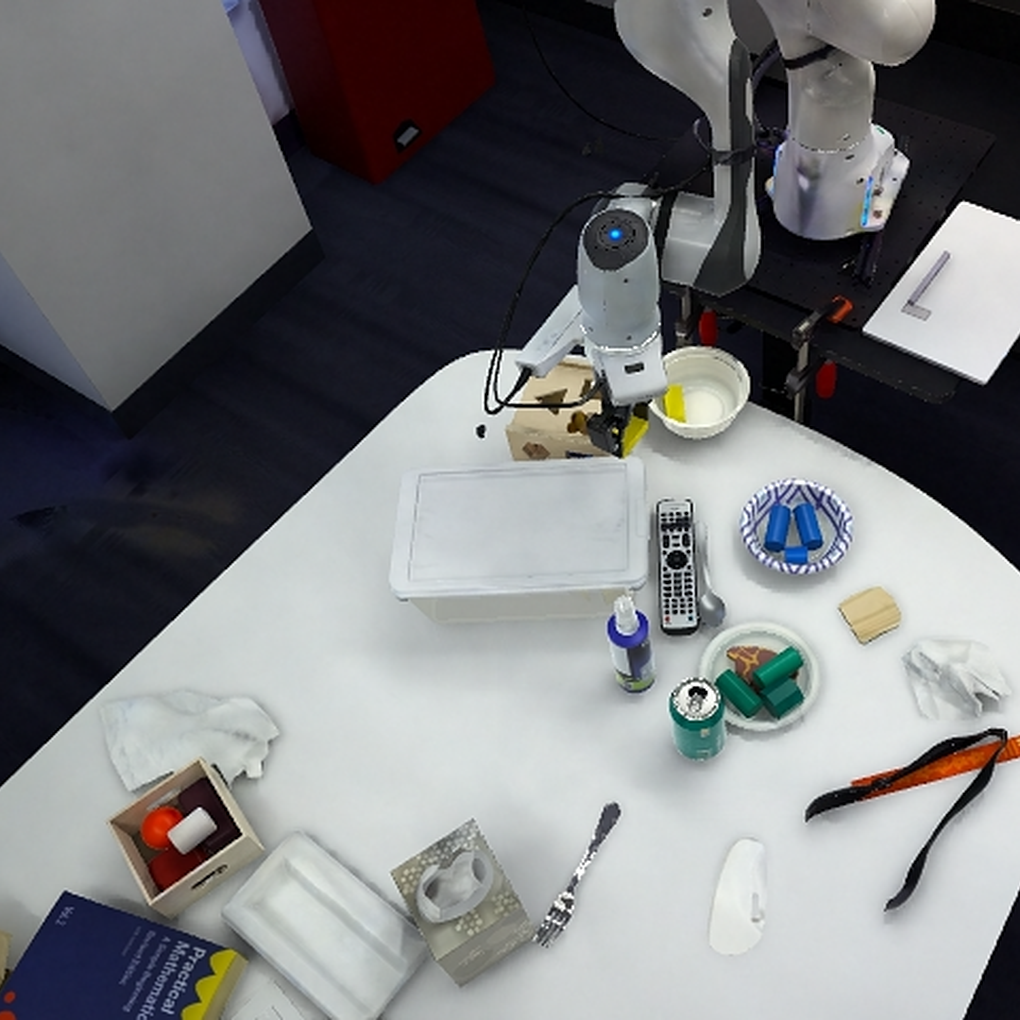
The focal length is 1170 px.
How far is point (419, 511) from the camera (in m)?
1.554
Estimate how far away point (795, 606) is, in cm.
155.7
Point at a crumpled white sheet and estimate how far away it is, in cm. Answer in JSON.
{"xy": [190, 734], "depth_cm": 150.6}
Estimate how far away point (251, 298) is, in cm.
294.8
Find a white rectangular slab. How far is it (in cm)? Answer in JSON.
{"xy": [978, 287], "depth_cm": 163.0}
